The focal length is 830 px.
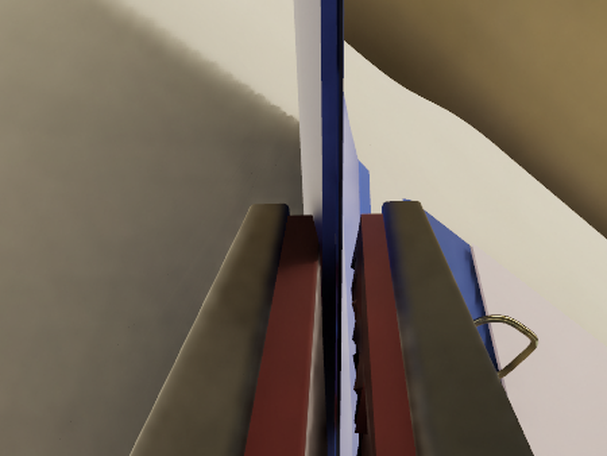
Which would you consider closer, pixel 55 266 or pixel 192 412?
pixel 192 412

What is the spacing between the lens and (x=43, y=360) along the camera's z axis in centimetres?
19.7

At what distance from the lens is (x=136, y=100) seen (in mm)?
307

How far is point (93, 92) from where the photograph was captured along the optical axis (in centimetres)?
29.1

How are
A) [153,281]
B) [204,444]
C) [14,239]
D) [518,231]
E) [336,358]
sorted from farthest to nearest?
[518,231]
[153,281]
[14,239]
[336,358]
[204,444]

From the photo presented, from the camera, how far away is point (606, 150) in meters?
0.667

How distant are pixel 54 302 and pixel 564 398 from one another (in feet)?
0.819

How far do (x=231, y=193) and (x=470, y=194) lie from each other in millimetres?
234

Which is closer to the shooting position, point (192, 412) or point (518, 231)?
point (192, 412)

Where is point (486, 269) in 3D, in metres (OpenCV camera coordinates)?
(0.092, 0.021, 0.416)

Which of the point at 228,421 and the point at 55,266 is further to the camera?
the point at 55,266

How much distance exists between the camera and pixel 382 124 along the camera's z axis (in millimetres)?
479

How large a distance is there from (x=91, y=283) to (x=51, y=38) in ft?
0.370

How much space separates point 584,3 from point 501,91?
88 millimetres

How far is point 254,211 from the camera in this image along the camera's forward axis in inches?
2.91

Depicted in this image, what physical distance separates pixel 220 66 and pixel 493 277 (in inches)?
6.67

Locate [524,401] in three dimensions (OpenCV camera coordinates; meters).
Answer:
(0.092, 0.072, 0.343)

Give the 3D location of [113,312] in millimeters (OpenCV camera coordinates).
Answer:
(-50, 22, 224)

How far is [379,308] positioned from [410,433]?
0.015m

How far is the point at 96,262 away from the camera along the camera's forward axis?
233 mm

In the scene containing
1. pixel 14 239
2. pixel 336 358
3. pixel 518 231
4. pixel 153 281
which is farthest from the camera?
pixel 518 231

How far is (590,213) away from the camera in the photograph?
701 mm

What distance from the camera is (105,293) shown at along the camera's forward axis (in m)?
0.227
